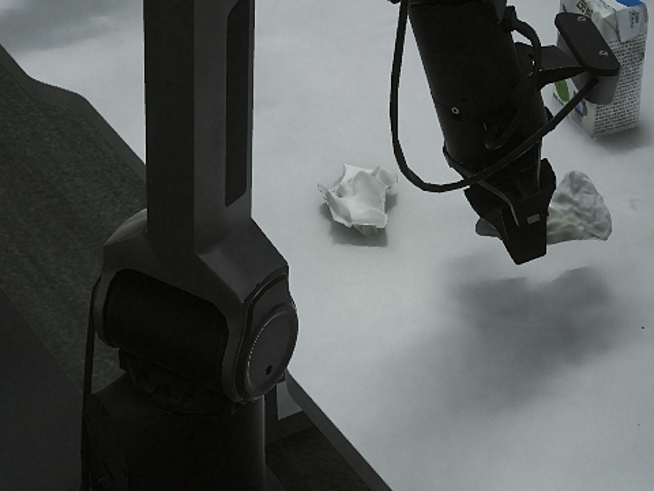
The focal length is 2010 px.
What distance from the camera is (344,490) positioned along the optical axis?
7.415 feet

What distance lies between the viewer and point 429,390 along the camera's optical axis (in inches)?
49.51

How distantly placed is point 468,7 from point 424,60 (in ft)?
0.18

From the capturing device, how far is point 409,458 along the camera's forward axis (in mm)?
1208

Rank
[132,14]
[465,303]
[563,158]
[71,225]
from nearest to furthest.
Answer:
1. [465,303]
2. [563,158]
3. [132,14]
4. [71,225]

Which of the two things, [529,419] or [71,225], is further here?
[71,225]

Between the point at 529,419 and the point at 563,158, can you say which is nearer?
the point at 529,419

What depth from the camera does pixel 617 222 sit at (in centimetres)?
139.4

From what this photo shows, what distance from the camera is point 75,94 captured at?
154.2 cm

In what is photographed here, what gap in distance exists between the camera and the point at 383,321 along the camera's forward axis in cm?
131.3

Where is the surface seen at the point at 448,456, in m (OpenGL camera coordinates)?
(0.074, -0.127, -1.210)

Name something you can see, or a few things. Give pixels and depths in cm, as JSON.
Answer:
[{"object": "white crumpled tissue", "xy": [360, 184], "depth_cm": 139.7}]

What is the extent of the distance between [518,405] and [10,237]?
59.44 inches

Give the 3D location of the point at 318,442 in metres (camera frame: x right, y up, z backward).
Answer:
(-0.010, -0.228, -2.324)

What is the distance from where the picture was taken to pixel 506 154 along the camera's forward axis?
1.24 m

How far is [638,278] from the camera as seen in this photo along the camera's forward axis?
4.409ft

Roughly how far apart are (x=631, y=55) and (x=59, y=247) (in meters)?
1.32

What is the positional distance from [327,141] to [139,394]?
450 millimetres
